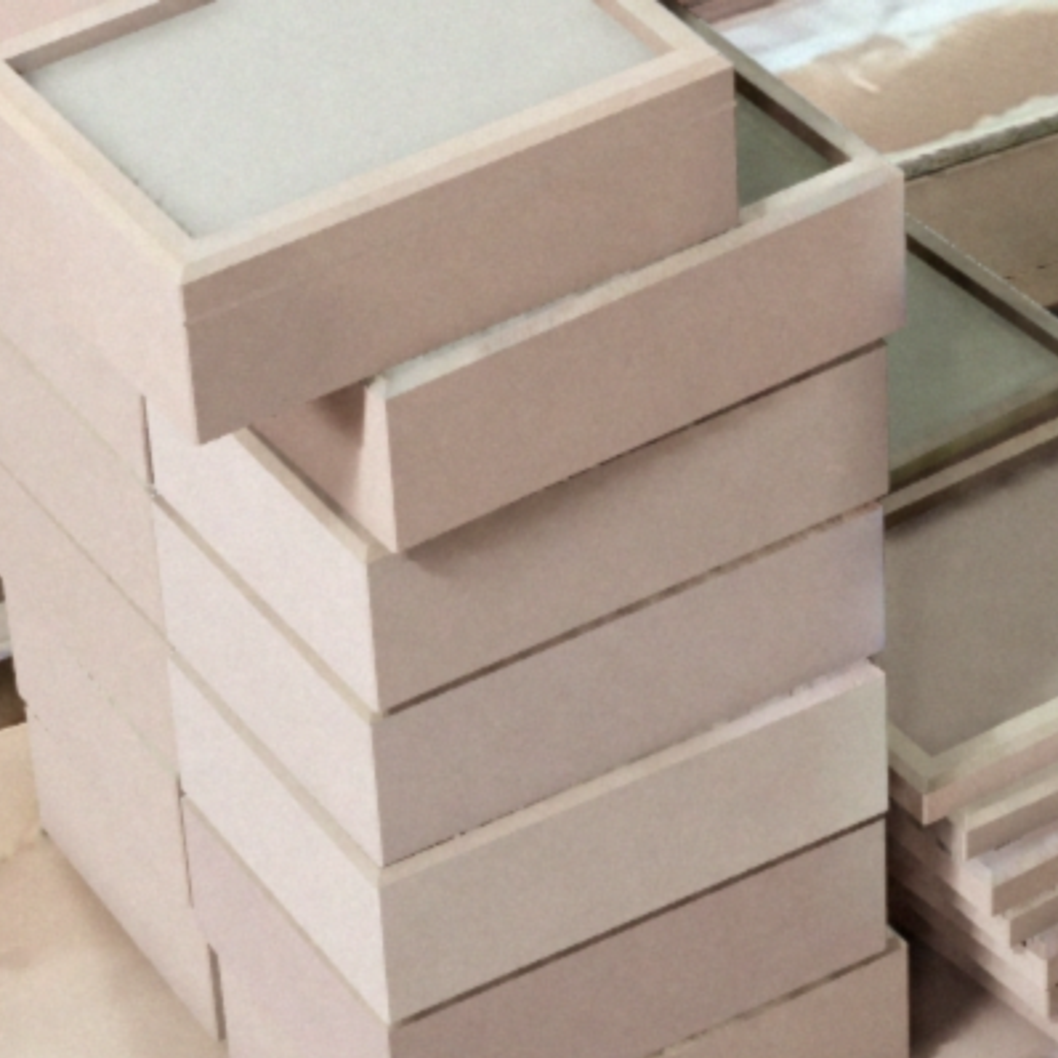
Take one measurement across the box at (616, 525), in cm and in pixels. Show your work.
True size ≈ 18.5 cm
Endpoints: (226, 558), (855, 506)
Apparent size = √((855 - 226)² + (558 - 506)²) = 631 px
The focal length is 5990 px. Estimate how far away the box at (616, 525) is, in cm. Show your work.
Distance = focal length × true size / apparent size = 5990 × 18.5 / 631 = 175.6 cm
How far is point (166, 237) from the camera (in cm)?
159.0
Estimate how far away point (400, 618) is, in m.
1.687
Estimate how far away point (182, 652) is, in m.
1.820
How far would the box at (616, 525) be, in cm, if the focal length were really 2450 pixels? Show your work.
Distance = focal length × true size / apparent size = 2450 × 18.5 / 631 = 71.8 cm
